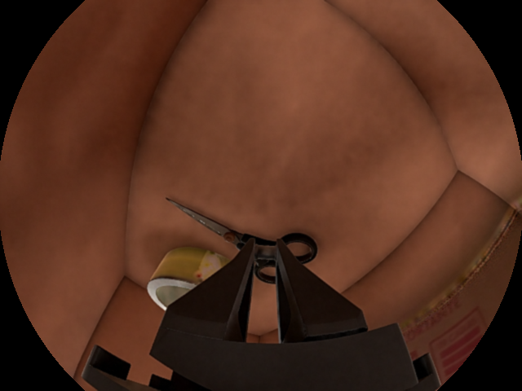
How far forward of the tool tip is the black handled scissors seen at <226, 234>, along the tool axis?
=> 2.1 cm.
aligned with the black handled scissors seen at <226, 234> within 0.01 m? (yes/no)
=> No.
